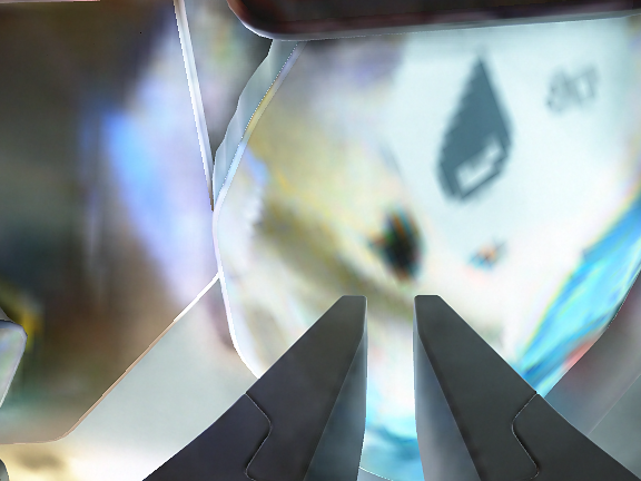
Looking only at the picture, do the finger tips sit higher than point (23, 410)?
Yes
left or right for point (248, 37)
Left
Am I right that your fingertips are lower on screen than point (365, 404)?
No
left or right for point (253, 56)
Left
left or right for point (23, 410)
Left
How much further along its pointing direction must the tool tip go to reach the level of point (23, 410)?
2.7 cm
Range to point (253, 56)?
14.2 cm
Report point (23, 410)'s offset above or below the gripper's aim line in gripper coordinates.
Down: 4.2 cm
